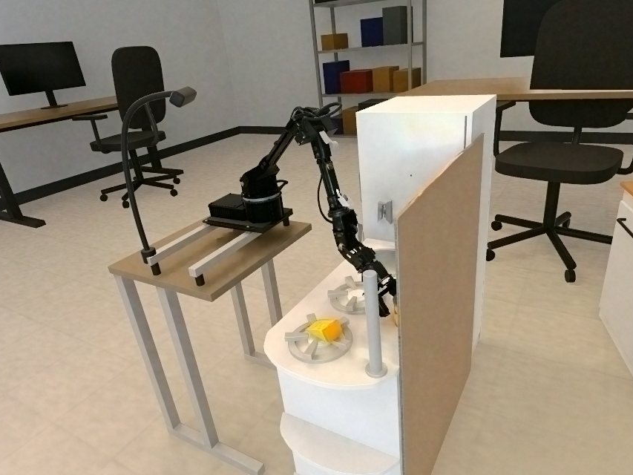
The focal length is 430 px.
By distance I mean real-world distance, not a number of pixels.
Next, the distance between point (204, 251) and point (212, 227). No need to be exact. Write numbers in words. seven centimetres
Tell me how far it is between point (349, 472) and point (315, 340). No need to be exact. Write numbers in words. twenty-seven centimetres
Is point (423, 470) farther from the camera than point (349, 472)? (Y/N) Y
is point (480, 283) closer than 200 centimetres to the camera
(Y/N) Y
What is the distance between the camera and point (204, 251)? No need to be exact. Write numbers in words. one hundred twelve centimetres
